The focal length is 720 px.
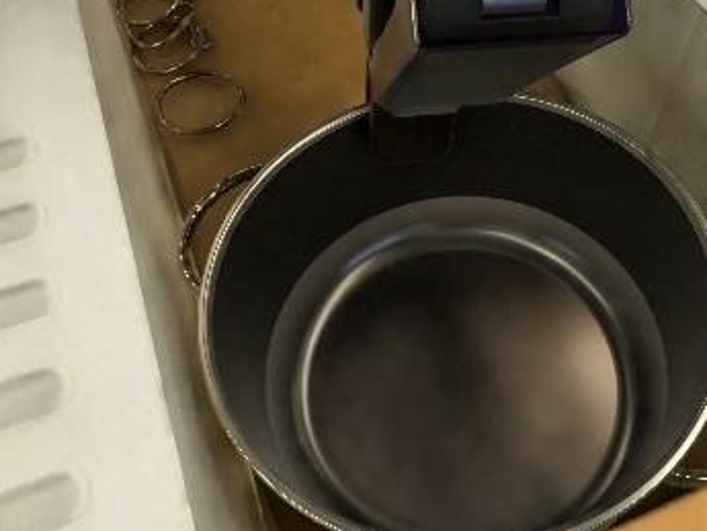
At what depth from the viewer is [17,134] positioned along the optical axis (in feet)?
0.497

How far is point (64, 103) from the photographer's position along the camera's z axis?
0.156m

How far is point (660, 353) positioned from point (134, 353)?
14.0cm

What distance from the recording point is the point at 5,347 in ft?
0.411

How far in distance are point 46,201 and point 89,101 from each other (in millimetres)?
27

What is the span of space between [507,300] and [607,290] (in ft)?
0.100

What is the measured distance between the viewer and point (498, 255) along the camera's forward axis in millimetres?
231

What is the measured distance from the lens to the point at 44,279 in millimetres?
132

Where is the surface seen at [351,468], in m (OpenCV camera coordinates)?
(0.000, 0.056, 0.203)

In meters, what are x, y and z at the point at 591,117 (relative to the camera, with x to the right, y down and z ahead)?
(0.061, -0.038, 0.178)

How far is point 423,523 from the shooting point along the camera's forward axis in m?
0.193

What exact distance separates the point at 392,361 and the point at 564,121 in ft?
0.283

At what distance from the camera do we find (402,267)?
234 millimetres

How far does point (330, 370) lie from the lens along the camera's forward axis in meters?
0.220

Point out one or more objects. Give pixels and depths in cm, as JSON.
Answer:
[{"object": "silver metal pot", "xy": [363, 396], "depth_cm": 21.4}]
